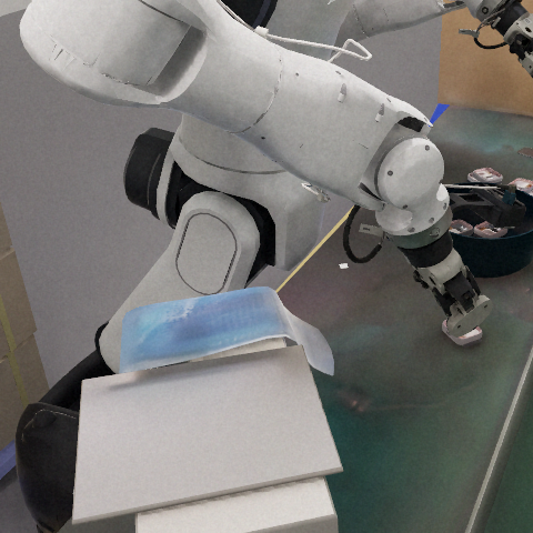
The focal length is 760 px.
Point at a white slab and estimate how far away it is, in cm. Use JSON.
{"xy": [134, 451], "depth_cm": 56.2}
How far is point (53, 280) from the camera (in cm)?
254.0
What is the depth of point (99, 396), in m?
0.614
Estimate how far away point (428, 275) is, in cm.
85.9
